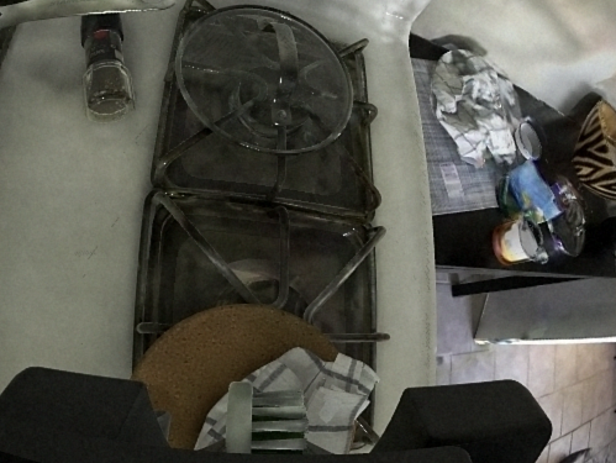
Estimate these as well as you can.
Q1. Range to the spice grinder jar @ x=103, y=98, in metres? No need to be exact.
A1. 0.27 m

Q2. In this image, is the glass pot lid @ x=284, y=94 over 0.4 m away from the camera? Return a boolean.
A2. False

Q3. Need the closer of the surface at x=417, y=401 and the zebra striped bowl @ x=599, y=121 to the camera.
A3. The surface at x=417, y=401

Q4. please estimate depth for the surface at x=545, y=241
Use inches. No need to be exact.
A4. 32 in

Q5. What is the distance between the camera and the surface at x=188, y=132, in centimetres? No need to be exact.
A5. 35 cm

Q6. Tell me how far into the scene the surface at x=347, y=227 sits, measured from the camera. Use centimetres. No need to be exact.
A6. 38 cm

